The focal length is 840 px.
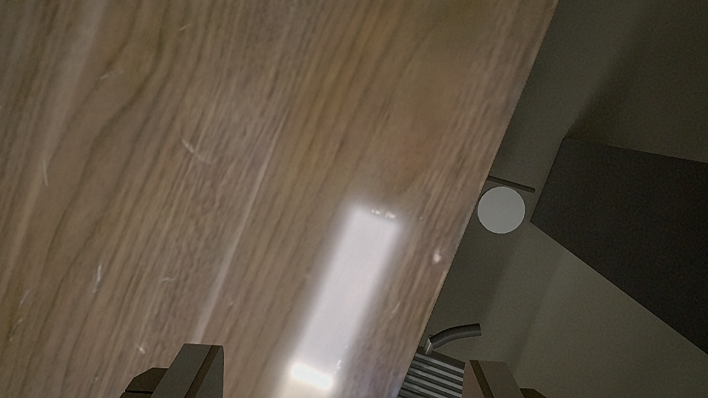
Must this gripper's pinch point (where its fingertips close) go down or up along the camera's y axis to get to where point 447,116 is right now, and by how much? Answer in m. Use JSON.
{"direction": "up", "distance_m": 0.081}

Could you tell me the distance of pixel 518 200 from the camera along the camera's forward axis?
0.99 metres

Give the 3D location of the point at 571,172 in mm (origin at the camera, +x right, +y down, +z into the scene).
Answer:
(304, -37, 1170)

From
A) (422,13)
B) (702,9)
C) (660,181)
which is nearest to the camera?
(422,13)

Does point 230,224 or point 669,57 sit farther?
point 669,57

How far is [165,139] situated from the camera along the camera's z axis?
435 millimetres

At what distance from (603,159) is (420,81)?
67.3 cm

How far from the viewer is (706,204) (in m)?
0.71

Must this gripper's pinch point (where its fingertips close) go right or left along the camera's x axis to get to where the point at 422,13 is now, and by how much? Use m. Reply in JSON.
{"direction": "right", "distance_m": 0.037}

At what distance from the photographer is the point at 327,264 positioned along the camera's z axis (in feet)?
1.45

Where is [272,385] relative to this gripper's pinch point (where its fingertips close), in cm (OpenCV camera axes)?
(-4.2, 6.1, 29.8)

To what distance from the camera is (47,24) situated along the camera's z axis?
430 mm

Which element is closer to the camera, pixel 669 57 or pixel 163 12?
pixel 163 12

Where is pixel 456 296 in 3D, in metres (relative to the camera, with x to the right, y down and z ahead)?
(0.163, 0.155, 1.325)

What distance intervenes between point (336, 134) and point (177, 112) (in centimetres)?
8.3

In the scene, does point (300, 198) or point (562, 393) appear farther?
point (562, 393)

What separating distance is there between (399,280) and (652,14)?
0.99m

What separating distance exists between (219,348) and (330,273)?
0.29 m

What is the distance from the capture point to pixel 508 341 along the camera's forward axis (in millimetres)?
1332

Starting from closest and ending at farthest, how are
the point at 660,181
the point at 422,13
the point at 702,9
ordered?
the point at 422,13
the point at 660,181
the point at 702,9

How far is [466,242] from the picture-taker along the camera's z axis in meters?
1.31

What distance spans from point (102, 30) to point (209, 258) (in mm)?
130

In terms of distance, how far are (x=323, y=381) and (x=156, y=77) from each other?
0.18 meters

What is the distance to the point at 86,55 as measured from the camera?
431mm

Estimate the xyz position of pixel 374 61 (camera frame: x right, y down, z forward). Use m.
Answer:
(0.010, -0.070, 0.429)

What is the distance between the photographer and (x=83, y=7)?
0.43 meters

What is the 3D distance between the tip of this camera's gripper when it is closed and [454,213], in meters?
0.29
